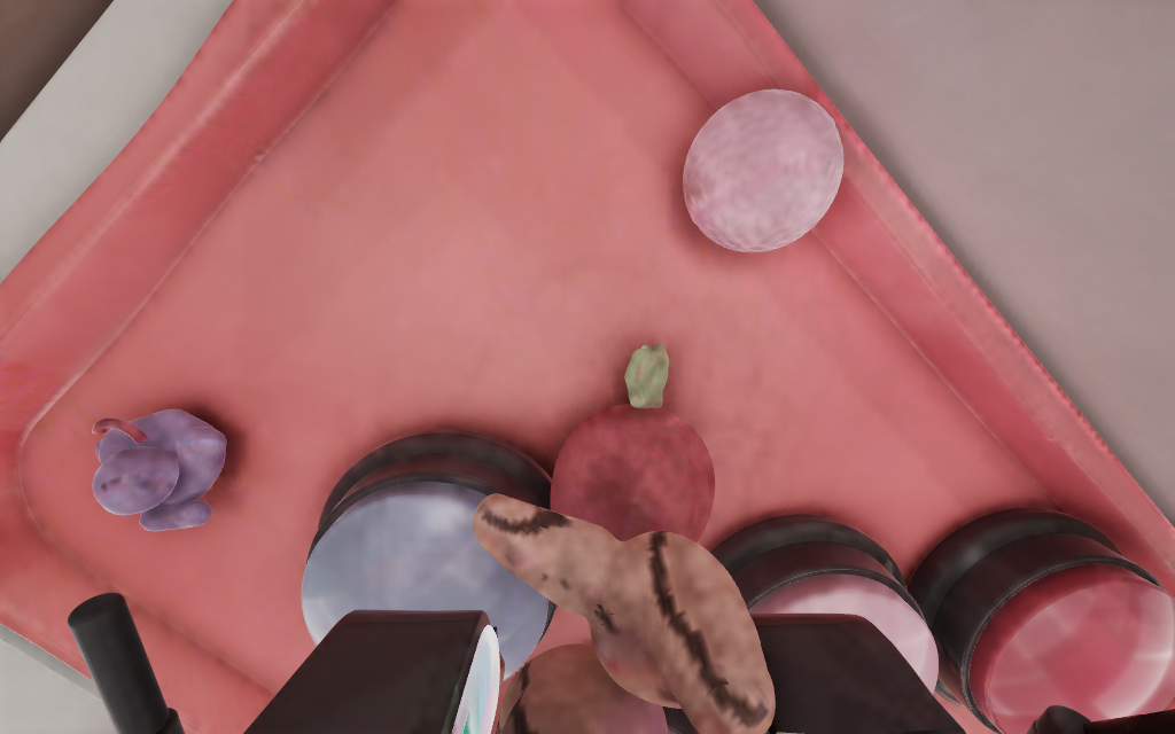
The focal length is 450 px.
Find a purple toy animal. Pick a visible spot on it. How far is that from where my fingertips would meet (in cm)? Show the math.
Where the fingertips would meet: at (600, 630), depth ≈ 9.5 cm
Purple toy animal: at (163, 485), depth ≈ 12.8 cm
Ahead = object depth - fingertip depth = 12.8 - 9.5 = 3.3 cm
Right of the fingertips ≈ -12.3 cm
Down from the fingertips ≈ -2.2 cm
Straight-line distance = √(ahead² + right² + down²) = √(3.3² + (-12.3)² + (-2.2)²) = 12.9 cm
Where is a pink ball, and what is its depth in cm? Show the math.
Pixel: (771, 161)
Edge pixels: (710, 117), (816, 223)
Size in the image = √((816 - 710)² + (223 - 117)²) = 150 px
Real size ≈ 3.9 cm
Distance from the camera = focal length × real size / size in the image = 450 × 3.9 / 150 = 11.7 cm
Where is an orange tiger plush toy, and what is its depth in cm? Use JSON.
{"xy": [692, 653], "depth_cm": 6.2}
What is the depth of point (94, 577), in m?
0.162
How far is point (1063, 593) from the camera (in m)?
0.147
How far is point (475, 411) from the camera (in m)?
0.158
